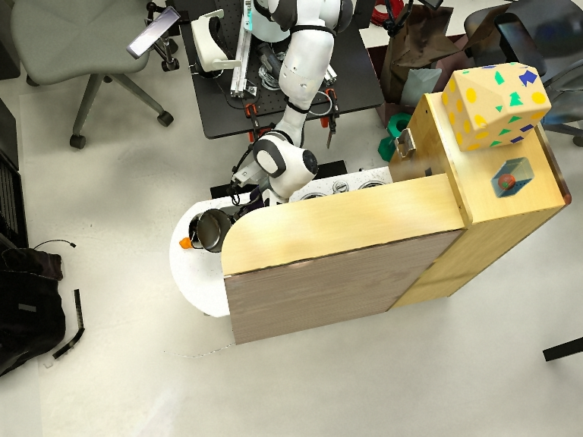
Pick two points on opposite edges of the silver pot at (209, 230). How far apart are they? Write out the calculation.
Physical size ~ 13.4 cm
Opposite edges: (200, 250), (217, 208)
Size in pixels = sqrt((217 - 200)**2 + (250 - 208)**2) = 45 px
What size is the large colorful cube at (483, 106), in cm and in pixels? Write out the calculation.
Physical size ~ 25.3 cm
Opposite edges: (446, 113), (547, 96)
Size in pixels = sqrt((547 - 446)**2 + (113 - 96)**2) = 102 px
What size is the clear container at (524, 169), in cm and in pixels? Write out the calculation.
Physical size ~ 11.8 cm
Opposite edges: (494, 192), (529, 161)
Size in pixels = sqrt((529 - 494)**2 + (192 - 161)**2) = 47 px
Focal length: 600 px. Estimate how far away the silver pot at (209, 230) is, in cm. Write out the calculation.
Depth = focal length * physical size / size in pixels = 600 * 13.4 / 45 = 178.7 cm
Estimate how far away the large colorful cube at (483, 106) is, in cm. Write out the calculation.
Depth = focal length * physical size / size in pixels = 600 * 25.3 / 102 = 148.8 cm
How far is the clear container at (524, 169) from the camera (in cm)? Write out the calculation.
Depth = focal length * physical size / size in pixels = 600 * 11.8 / 47 = 150.6 cm
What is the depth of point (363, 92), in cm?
198.2
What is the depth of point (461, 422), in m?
2.307
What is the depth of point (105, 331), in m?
2.348
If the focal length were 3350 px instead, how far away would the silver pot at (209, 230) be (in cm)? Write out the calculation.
Depth = focal length * physical size / size in pixels = 3350 * 13.4 / 45 = 997.6 cm
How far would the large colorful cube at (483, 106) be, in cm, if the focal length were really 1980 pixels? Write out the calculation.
Depth = focal length * physical size / size in pixels = 1980 * 25.3 / 102 = 491.1 cm
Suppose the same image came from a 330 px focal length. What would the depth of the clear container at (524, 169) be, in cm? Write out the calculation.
Depth = focal length * physical size / size in pixels = 330 * 11.8 / 47 = 82.9 cm
